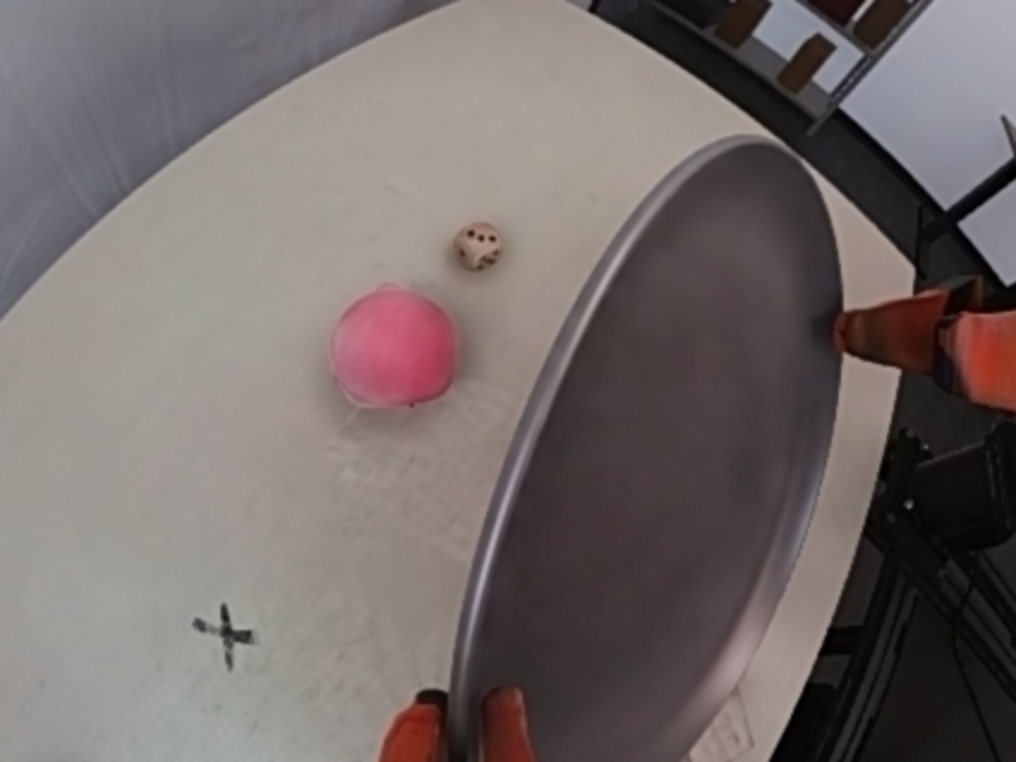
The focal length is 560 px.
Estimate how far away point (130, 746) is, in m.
0.260
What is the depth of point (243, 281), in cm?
36.2
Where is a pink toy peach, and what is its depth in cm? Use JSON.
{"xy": [403, 346], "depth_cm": 29.3}
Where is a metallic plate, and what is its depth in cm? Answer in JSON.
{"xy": [722, 408], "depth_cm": 17.6}
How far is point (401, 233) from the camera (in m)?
0.404
